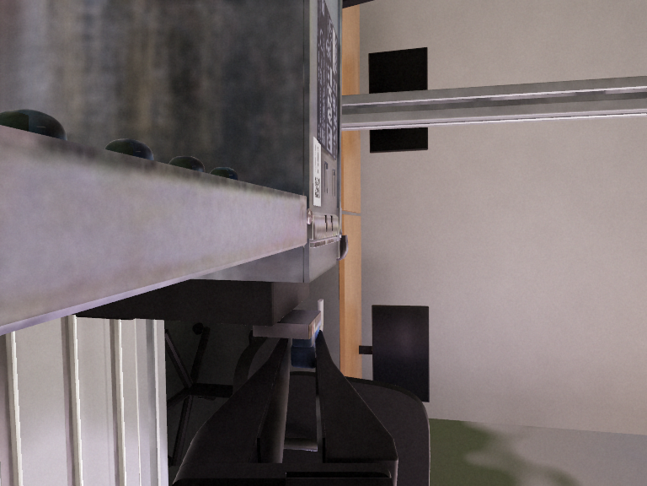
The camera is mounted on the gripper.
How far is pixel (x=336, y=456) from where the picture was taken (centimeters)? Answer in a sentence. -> Measured from the camera, pixel (x=336, y=456) is 10.8 cm away.
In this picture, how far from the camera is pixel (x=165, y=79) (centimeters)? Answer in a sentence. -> In camera coordinates, pixel (x=165, y=79) has a depth of 14.8 cm.
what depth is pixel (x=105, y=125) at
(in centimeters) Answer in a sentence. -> Pixel (x=105, y=125) has a depth from the camera of 15.4 cm.
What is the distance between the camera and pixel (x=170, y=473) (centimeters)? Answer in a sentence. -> The camera sees pixel (x=170, y=473) at a depth of 169.7 cm.
